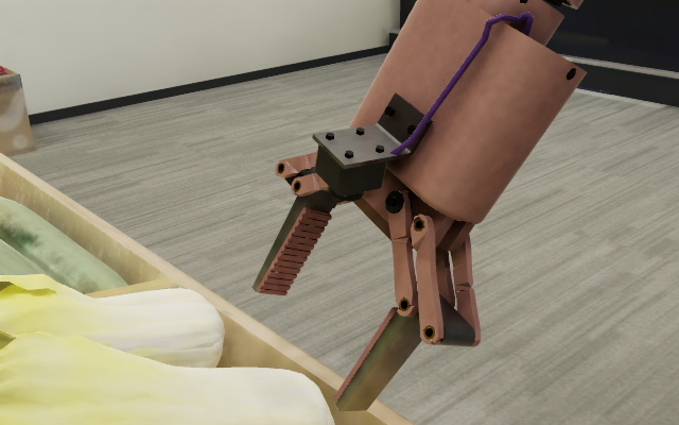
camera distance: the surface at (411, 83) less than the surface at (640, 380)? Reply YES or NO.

YES.

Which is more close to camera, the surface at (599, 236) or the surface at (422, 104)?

The surface at (422, 104).

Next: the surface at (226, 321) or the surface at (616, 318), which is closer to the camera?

The surface at (226, 321).

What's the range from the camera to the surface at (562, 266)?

~1.96 m.

